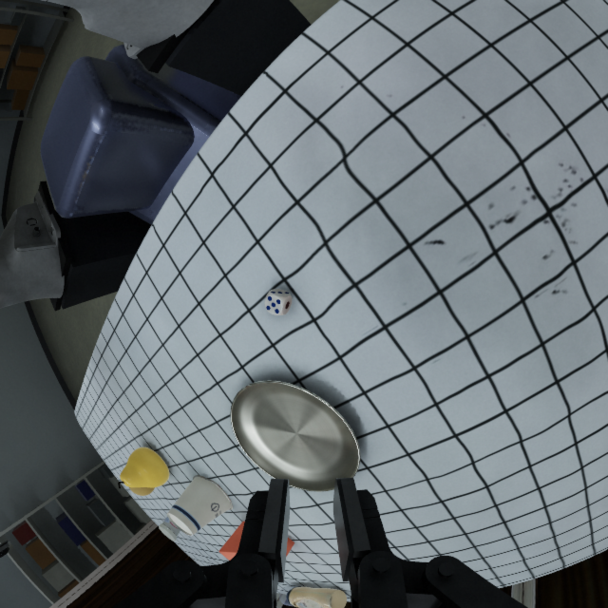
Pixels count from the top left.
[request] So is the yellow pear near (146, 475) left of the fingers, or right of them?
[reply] left
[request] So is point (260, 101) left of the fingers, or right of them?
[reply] left
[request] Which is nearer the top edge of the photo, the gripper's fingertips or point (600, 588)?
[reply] the gripper's fingertips
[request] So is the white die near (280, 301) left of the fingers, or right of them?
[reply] left
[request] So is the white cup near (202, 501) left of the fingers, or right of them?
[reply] left
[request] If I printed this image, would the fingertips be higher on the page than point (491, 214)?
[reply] no
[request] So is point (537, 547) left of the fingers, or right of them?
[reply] right
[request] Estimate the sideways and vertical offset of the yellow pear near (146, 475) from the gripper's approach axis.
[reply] left 10.2 inches and down 10.0 inches
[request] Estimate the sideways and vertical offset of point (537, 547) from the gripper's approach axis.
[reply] right 10.6 inches and down 8.7 inches
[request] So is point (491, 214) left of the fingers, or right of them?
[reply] right
